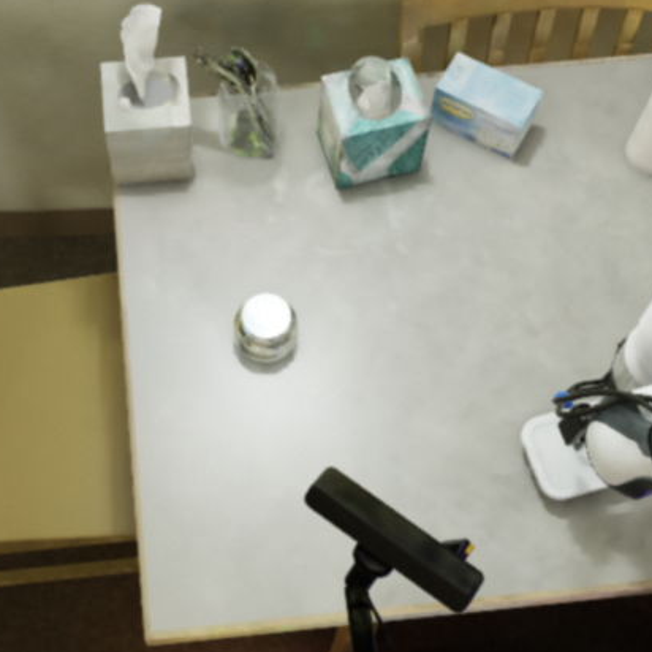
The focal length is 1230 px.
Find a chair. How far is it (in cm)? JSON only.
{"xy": [54, 420], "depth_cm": 185.8}
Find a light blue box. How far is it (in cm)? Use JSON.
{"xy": [494, 94], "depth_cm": 163.4}
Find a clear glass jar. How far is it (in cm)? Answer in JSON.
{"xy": [257, 127], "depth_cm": 160.2}
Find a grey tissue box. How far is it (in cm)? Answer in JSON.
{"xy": [135, 98], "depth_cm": 157.3}
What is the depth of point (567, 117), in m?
1.714
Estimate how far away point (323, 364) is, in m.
1.564
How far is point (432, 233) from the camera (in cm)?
164.1
